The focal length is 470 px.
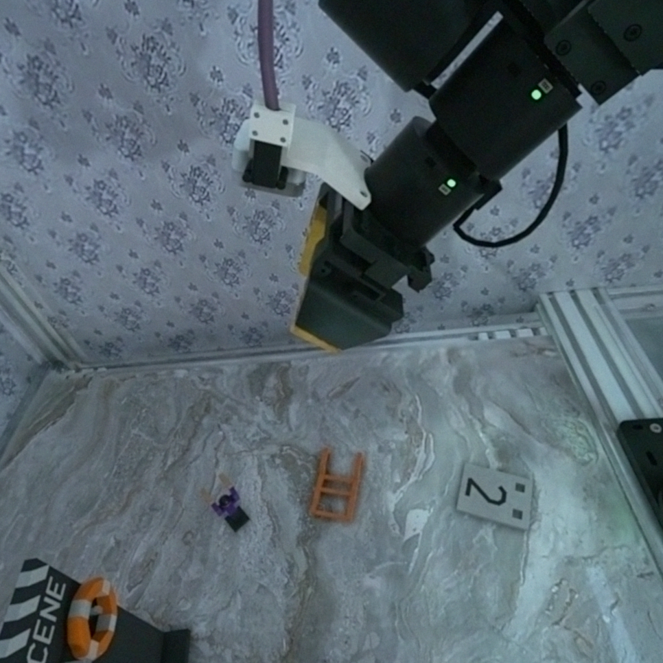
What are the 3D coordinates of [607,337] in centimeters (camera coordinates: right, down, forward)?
(35.1, 0.7, 59.4)

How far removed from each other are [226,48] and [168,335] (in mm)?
419

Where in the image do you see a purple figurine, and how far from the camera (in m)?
[236,520], 0.482 m

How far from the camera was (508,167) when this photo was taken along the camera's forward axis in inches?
9.28

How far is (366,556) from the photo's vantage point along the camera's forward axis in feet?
1.476

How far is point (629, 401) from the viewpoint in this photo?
538mm

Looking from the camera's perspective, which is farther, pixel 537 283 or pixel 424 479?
pixel 537 283

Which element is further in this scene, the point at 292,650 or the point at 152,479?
the point at 152,479

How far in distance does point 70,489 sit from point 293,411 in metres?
0.273

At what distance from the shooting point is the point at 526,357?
1.926ft

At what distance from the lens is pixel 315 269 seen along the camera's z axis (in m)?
0.252

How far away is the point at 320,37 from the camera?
1.421 ft

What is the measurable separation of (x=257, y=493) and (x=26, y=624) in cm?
26.4

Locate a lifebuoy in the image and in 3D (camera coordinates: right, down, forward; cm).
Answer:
(84, 643), at (-15.3, 19.3, 28.8)

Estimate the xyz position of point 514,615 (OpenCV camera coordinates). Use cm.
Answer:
(15.7, 24.4, 40.2)

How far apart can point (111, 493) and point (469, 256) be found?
525 millimetres

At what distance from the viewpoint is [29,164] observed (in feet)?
1.700

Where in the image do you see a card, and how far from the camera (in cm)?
[486,493], 47.1 cm

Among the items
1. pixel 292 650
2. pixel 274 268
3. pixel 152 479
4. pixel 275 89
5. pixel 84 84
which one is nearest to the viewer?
pixel 275 89

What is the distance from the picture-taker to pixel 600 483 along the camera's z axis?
1.539 feet
